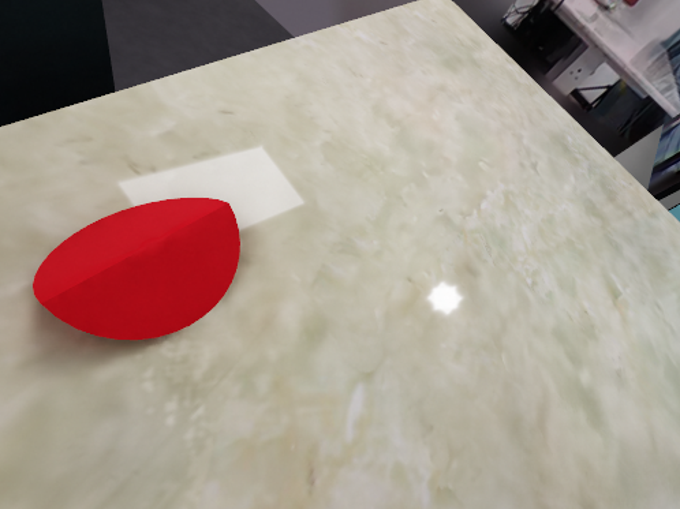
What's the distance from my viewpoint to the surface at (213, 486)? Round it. Around 6 inches
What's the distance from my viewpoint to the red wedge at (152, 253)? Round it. Around 6 inches
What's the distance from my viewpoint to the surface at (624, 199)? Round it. Around 19 inches
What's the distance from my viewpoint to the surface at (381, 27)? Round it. Around 16 inches
